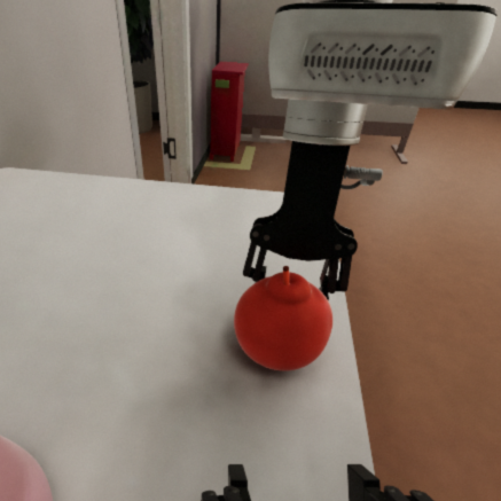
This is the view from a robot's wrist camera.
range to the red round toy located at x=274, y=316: 27.4 cm.
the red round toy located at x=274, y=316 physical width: 7.8 cm.
